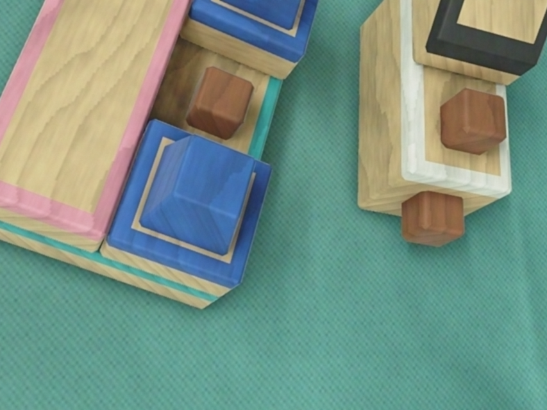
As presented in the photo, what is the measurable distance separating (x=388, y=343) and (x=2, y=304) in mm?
105

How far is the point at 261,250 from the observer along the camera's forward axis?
206 millimetres

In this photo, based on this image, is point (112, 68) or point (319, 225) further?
point (319, 225)

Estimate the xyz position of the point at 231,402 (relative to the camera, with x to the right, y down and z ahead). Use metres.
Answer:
(-0.011, 0.051, 0.190)

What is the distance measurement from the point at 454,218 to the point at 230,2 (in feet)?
0.272

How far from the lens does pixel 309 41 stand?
0.234 metres

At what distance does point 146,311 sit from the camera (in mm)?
190

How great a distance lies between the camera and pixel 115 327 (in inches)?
7.32

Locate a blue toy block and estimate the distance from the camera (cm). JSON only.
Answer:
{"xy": [218, 206], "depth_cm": 15.3}

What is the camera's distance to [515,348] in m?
0.226

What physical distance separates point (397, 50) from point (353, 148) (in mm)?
33

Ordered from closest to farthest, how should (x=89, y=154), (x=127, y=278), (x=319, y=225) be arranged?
1. (x=89, y=154)
2. (x=127, y=278)
3. (x=319, y=225)

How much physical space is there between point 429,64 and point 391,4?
1.15 inches

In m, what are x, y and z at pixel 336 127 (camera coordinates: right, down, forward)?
(0.019, -0.024, 0.228)

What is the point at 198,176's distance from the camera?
15.3 cm

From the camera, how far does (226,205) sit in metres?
0.153

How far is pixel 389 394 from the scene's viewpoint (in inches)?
8.13

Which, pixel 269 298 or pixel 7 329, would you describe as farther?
pixel 269 298
